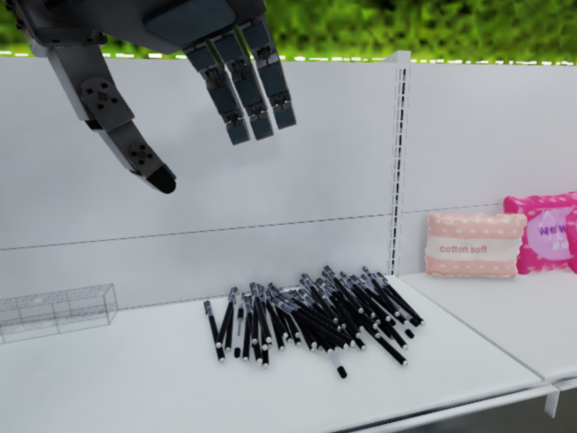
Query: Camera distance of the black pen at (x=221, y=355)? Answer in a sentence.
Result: The black pen at (x=221, y=355) appears at a camera distance of 13.3 inches.
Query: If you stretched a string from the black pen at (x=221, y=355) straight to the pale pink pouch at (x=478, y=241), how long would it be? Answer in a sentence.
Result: The Euclidean distance from the black pen at (x=221, y=355) to the pale pink pouch at (x=478, y=241) measures 20.6 inches.
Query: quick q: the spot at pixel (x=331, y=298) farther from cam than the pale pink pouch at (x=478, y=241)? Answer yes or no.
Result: No
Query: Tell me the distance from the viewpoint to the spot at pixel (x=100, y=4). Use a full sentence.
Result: The distance between the camera and the spot at pixel (x=100, y=4) comes out to 4.6 inches.
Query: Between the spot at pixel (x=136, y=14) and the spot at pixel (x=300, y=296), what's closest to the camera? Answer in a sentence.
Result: Of the spot at pixel (x=136, y=14) and the spot at pixel (x=300, y=296), nearest the camera position is the spot at pixel (x=136, y=14).
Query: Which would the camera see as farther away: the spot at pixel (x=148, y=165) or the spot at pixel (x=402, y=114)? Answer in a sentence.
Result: Of the spot at pixel (x=148, y=165) and the spot at pixel (x=402, y=114), the more distant from the viewpoint is the spot at pixel (x=402, y=114).
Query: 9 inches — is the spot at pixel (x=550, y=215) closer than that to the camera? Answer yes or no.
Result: No
